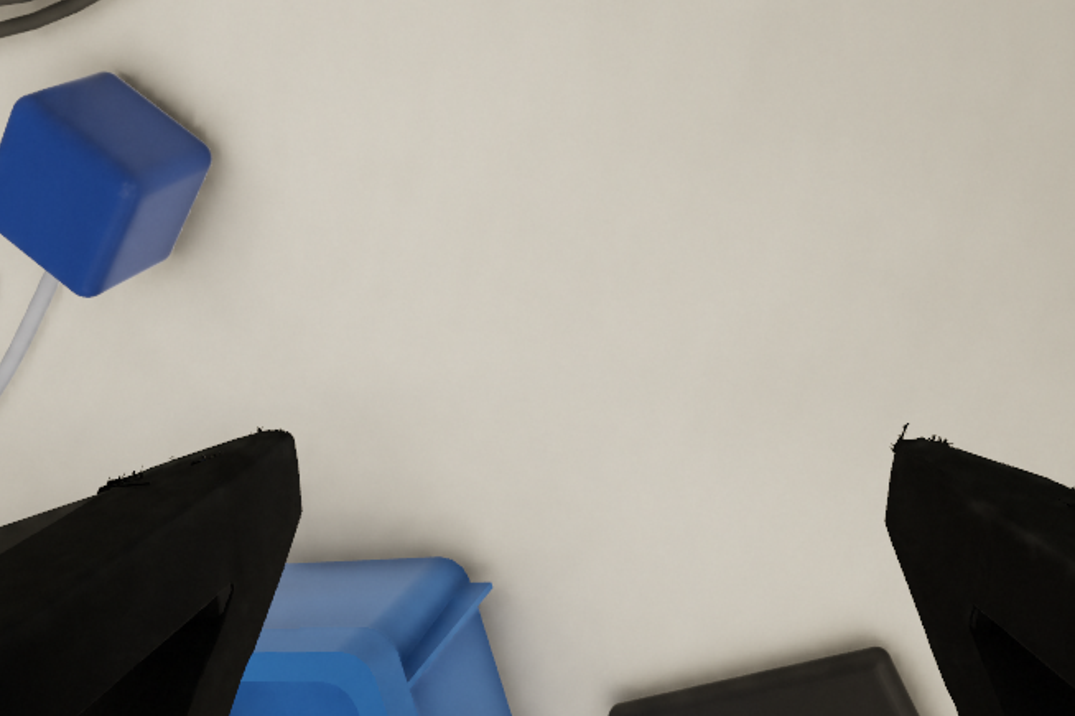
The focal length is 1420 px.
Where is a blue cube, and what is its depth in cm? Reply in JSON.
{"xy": [91, 185], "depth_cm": 38.9}
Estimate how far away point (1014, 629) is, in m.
0.127
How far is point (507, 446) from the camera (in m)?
0.412
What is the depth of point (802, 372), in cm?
36.6
